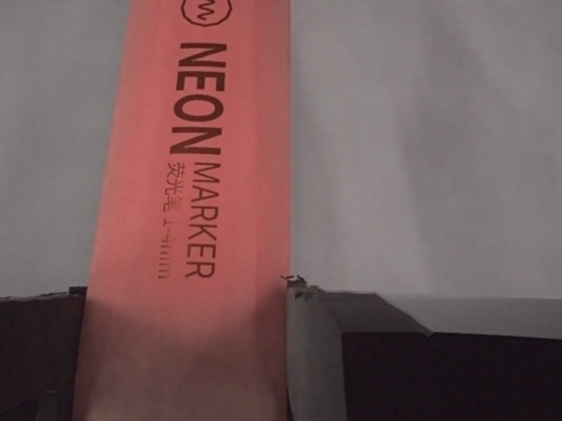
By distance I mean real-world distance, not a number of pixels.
the spot at pixel (158, 207) to the spot at pixel (479, 245) straight line = 3.3 in.
measured distance the spot at pixel (464, 20) to the spot at pixel (120, 380) = 4.9 in.
distance the spot at pixel (80, 213) to the spot at pixel (305, 122) = 2.1 in.
the spot at pixel (158, 207) depth value = 2.7 in.
the spot at pixel (464, 20) z distance from camera = 5.7 in.
the spot at pixel (263, 415) z-depth = 2.4 in.
distance from camera to the spot at pixel (80, 213) = 4.8 in.
